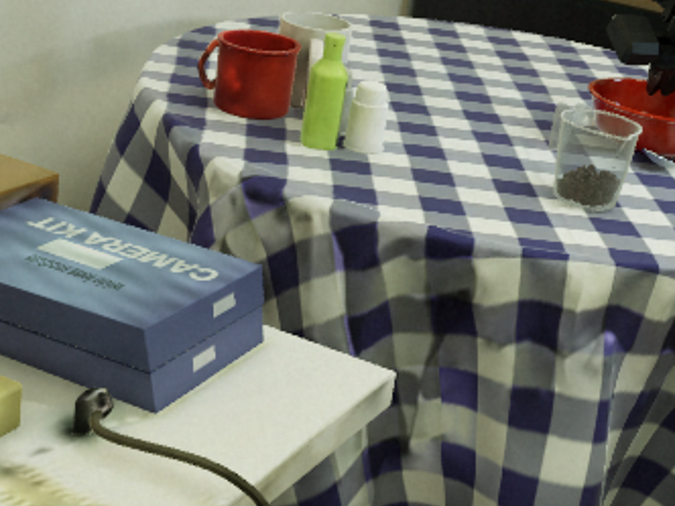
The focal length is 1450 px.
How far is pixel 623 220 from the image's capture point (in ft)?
4.796

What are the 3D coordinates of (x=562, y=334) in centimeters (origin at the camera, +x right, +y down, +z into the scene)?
(20.9, 7.6, 135.1)

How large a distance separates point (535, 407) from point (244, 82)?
19.06 inches

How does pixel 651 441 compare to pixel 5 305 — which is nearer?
pixel 5 305

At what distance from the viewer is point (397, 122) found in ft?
5.451

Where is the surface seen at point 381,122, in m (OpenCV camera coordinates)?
(0.046, -0.137, 1.535)

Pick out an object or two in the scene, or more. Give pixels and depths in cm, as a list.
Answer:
- green bottle (326,135): 152.4 cm
- clear measuring cup (590,167): 145.0 cm
- white shaker (373,112): 152.5 cm
- blue carton (72,299): 96.6 cm
- red mug (247,80): 157.3 cm

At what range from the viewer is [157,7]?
2.078 metres

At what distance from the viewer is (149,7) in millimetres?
2060

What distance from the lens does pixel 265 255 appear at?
1.441m

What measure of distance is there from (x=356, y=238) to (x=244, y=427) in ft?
1.401

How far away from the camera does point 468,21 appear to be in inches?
107.66

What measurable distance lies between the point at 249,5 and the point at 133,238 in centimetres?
128.5

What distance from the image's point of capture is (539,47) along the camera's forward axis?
210.8 cm

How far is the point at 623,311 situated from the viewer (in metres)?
1.358

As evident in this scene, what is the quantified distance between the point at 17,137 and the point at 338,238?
0.665 m

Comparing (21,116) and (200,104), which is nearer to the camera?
(200,104)

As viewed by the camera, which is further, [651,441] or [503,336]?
[651,441]
